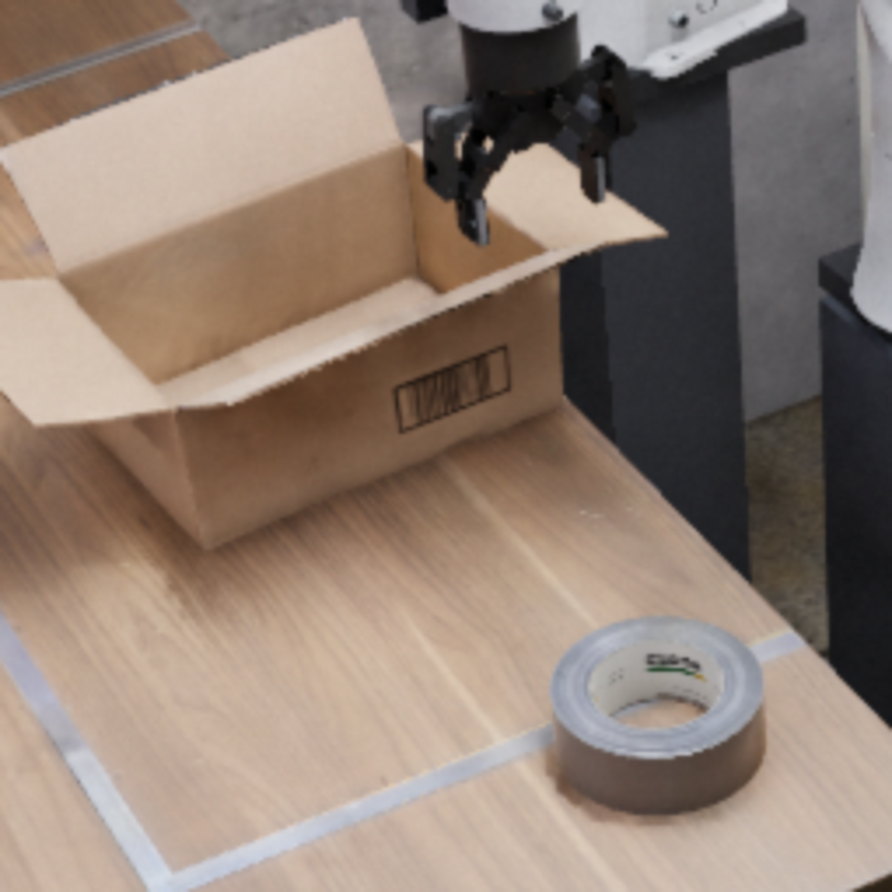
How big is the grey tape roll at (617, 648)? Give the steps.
True span ≈ 13.4 cm
Edges: (552, 715), (766, 715)
Span in the image = 766 − 552 = 214 px
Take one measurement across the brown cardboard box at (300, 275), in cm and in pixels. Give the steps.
True span ≈ 35.0 cm
Edges: (214, 63), (382, 475)
Span in the image = √((382 − 214)² + (475 − 63)²) = 445 px
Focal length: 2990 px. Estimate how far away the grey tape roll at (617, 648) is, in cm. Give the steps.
Depth = focal length × true span ÷ span in the image = 2990 × 13.4 ÷ 214 = 187.2 cm
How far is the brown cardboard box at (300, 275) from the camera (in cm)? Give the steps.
Depth = focal length × true span ÷ span in the image = 2990 × 35.0 ÷ 445 = 235.2 cm
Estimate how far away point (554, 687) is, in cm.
191.1
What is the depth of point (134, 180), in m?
2.249
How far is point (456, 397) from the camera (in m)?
2.195
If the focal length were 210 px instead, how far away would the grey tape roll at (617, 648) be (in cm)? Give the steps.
Depth = focal length × true span ÷ span in the image = 210 × 13.4 ÷ 214 = 13.1 cm
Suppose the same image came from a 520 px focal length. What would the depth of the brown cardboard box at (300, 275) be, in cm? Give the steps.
Depth = focal length × true span ÷ span in the image = 520 × 35.0 ÷ 445 = 40.9 cm
